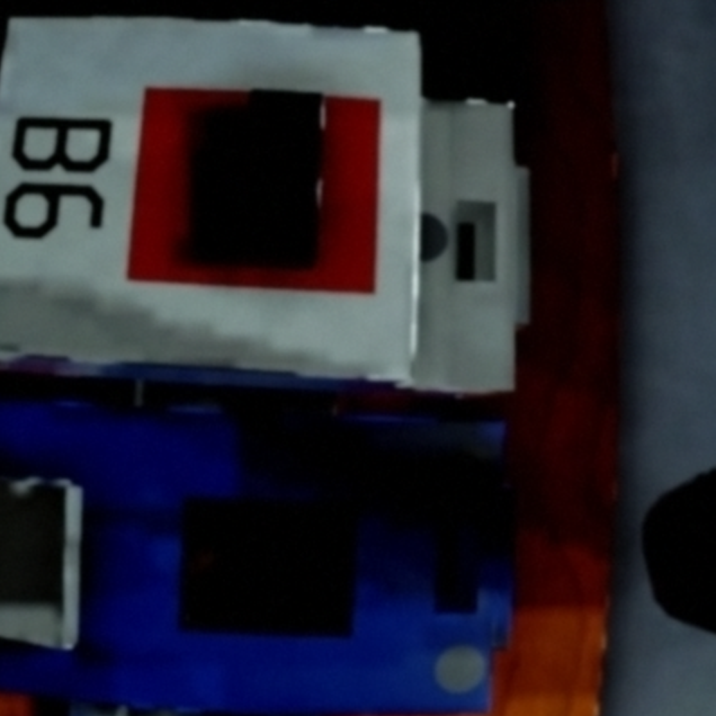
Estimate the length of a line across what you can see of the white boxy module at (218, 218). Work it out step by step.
True size ≈ 3.7 cm
Opposite edges: (208, 384), (231, 21)
Apparent size = √((231 - 208)² + (384 - 21)²) = 364 px
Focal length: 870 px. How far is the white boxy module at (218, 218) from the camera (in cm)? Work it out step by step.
Distance = focal length · true size / apparent size = 870 · 3.7 / 364 = 8.8 cm
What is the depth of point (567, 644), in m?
0.117
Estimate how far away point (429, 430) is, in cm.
9.8
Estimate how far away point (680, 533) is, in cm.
6.8
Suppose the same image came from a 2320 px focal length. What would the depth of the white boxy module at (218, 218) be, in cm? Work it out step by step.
Distance = focal length · true size / apparent size = 2320 · 3.7 / 364 = 23.6 cm
